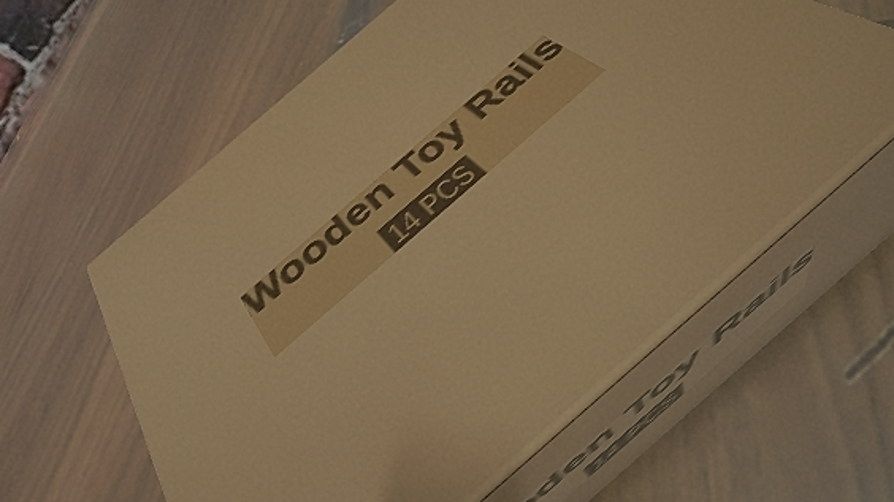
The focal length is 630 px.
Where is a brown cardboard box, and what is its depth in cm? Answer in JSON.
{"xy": [359, 309], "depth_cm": 16.4}
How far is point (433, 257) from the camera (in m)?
0.162
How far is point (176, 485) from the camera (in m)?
0.160
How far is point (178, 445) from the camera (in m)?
0.166
